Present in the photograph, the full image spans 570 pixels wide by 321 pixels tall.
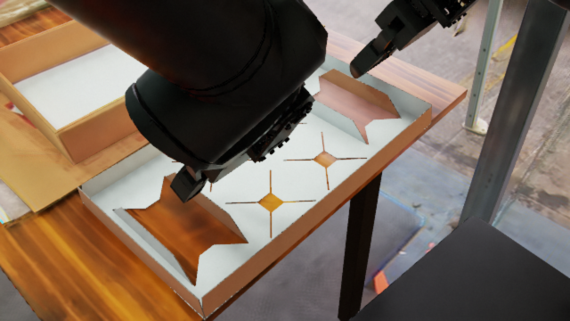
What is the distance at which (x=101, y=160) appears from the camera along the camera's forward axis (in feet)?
2.440

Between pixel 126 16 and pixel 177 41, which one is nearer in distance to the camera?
pixel 126 16

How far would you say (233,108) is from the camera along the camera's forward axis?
0.326 m

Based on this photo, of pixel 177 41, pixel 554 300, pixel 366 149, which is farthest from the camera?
pixel 554 300

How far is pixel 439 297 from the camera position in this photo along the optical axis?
109.7 cm

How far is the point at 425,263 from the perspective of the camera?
115.8 centimetres

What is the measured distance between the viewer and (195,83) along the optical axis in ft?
0.942

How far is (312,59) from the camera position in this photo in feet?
1.084

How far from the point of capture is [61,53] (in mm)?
924

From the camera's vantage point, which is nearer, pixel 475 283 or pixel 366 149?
pixel 366 149

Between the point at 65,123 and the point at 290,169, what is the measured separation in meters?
0.360

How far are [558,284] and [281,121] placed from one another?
0.955 m

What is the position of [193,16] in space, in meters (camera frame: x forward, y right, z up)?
(0.234, -0.041, 0.065)

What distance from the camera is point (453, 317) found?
1.062 meters

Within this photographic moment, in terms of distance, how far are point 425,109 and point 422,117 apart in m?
0.031

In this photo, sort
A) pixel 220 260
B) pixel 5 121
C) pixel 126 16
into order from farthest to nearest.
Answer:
pixel 5 121
pixel 220 260
pixel 126 16

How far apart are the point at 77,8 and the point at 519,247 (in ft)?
3.893

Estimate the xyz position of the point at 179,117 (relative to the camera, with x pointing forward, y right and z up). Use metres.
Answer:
(0.322, -0.065, 0.027)

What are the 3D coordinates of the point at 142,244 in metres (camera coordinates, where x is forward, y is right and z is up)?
(0.642, -0.175, -0.104)

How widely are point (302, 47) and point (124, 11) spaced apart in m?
0.134

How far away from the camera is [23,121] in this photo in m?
0.811

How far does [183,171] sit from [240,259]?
0.433 ft

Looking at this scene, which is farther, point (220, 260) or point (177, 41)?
point (220, 260)
